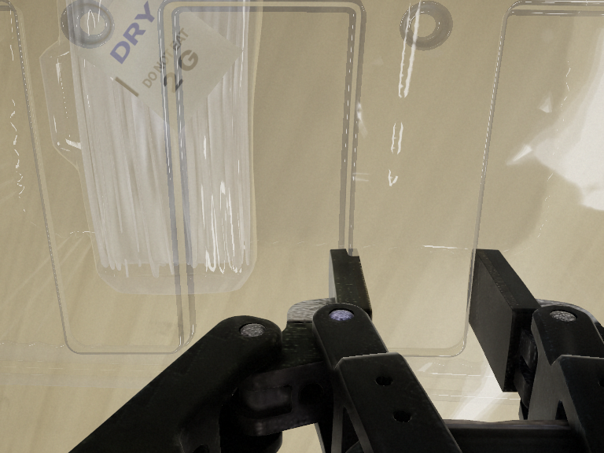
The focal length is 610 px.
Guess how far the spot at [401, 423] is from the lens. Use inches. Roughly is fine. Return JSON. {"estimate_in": 3}
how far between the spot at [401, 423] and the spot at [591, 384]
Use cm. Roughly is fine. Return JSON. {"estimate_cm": 3}
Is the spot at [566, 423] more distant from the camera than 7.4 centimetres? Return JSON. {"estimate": true}
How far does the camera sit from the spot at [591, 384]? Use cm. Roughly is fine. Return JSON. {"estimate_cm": 10}
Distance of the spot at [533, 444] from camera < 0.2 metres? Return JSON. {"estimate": true}
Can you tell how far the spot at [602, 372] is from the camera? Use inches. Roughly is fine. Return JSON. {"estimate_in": 4}
